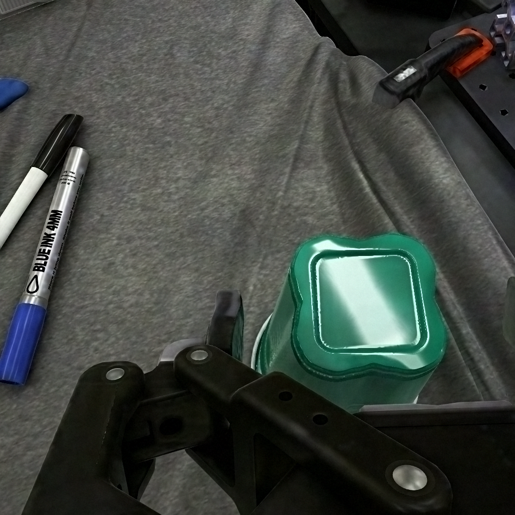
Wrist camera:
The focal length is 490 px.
I need to point straight at the point at (448, 341). How much left/right, how much up/down? A rough figure will do. Reply in plain English.
Lining up the fingers on the point at (448, 341) means moving them 0.07 meters to the right and 0.07 meters down.
Relative to the gripper, how far over to the left or right is the point at (198, 181)? A rough figure will do. Reply in plain English.
Lining my fingers up with the point at (198, 181) takes a sideways move of 0.08 meters to the left.
Looking at the wrist camera feed, what's the up/down separation between the point at (355, 22) and the gripper's pointing line? A rough figure will do. Reply in plain English.
The gripper's vertical error to the point at (355, 22), expressed in its own frame, is 0.11 meters up.
Does the TCP fall short of the point at (448, 341) after 0.04 meters along its heading?
Yep.
Teleop check — nudging the hand 0.43 meters forward, would it still be short of the point at (198, 181)?
Nope.
